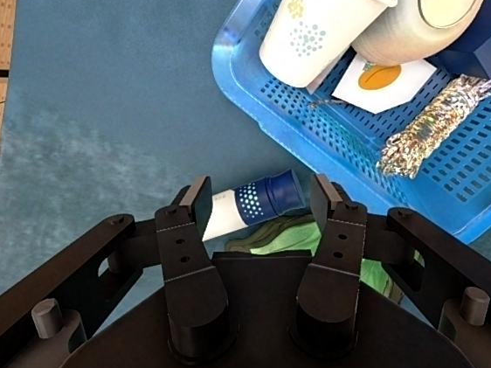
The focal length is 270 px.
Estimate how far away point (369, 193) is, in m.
0.223
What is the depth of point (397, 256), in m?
0.103
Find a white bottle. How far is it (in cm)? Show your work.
Pixel: (231, 205)
Edge pixels: (228, 190), (241, 228)
Span in the image = √((241 - 228)² + (228 - 190)²) = 40 px
True span ≈ 4.6 cm
Distance from the camera = focal length · true span / span in the image = 270 · 4.6 / 40 = 31.1 cm
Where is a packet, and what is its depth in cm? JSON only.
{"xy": [383, 91], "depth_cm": 28.5}
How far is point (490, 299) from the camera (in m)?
0.065
